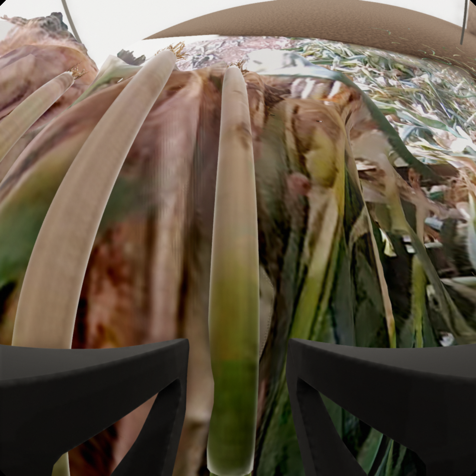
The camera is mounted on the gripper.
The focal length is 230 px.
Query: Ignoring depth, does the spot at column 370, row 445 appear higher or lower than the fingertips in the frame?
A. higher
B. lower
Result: B.
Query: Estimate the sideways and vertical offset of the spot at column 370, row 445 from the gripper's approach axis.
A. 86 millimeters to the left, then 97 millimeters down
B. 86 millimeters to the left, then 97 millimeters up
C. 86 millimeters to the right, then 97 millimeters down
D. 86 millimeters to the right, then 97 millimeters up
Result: C.
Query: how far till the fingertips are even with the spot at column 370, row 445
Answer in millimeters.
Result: 17 millimeters
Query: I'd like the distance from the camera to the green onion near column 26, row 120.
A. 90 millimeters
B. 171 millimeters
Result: A.
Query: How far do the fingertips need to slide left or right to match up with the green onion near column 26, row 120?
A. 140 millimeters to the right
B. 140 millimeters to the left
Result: B.
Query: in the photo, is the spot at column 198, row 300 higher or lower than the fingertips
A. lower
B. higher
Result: B.
